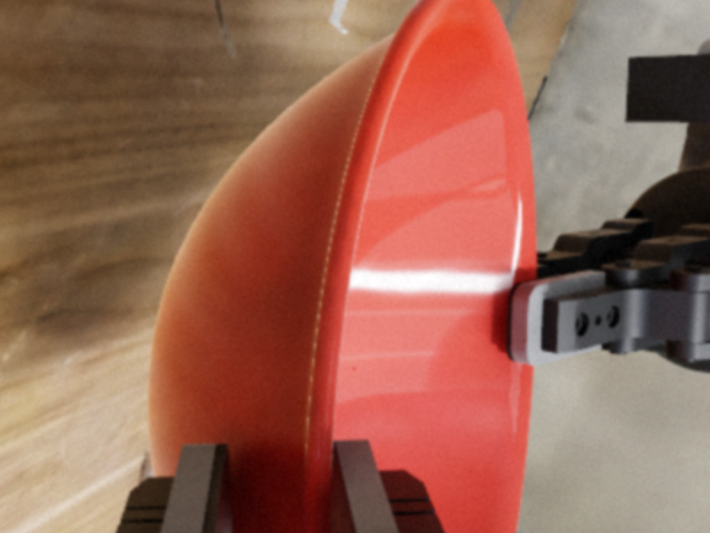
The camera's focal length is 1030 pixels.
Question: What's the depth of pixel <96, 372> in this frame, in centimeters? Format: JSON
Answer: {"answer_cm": 31.1}

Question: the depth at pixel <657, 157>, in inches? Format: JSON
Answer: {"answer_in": 32.8}

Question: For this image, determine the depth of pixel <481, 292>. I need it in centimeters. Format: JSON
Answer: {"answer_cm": 28.3}

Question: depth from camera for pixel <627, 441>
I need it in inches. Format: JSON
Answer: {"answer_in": 34.2}

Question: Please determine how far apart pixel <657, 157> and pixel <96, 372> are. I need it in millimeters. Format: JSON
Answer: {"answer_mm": 623}

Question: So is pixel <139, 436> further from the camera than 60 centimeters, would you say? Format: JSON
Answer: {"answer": false}

